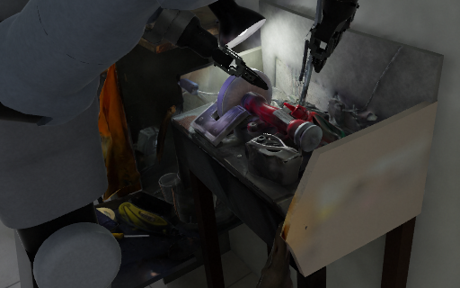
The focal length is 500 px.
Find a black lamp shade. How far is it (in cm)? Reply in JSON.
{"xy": [239, 17], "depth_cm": 114.3}
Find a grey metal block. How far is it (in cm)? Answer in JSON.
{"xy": [278, 166], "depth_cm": 94.4}
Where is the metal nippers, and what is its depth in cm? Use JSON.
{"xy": [287, 149], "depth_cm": 93.8}
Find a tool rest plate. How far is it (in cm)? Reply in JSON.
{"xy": [216, 129], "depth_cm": 108.7}
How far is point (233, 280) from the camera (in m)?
1.922
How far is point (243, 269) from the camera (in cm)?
196.5
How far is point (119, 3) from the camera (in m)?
0.327
